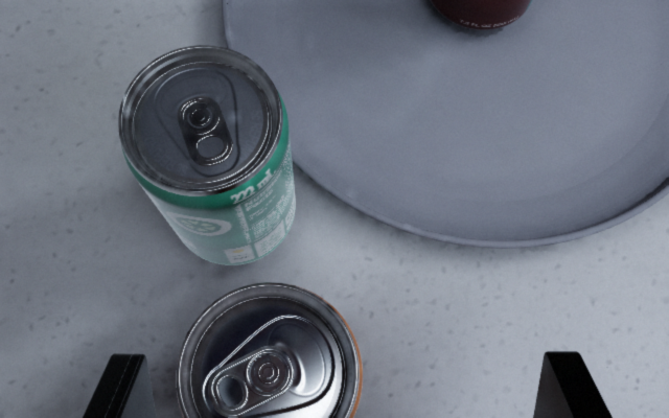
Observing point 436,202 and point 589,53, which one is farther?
point 589,53

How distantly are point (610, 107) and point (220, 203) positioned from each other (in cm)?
22.0

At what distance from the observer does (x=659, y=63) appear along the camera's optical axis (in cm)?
34.9

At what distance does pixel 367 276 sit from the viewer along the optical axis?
314mm

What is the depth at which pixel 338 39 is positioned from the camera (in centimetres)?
34.8

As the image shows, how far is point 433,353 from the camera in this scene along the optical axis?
30.4cm

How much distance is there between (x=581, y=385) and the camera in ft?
0.435

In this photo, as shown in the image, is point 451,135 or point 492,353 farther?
point 451,135

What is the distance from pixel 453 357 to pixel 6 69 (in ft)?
0.858

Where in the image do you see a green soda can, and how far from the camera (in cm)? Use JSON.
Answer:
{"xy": [237, 156], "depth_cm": 22.1}

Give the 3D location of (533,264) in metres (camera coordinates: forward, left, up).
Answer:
(0.318, -0.094, -0.026)

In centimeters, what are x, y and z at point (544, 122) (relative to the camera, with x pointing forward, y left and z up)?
(33.7, -10.5, 4.3)

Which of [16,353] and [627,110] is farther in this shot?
[627,110]

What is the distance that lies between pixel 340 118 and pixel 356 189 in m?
0.040

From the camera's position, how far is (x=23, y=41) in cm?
34.6

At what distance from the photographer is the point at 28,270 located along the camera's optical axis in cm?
31.0

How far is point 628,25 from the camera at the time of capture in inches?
13.99
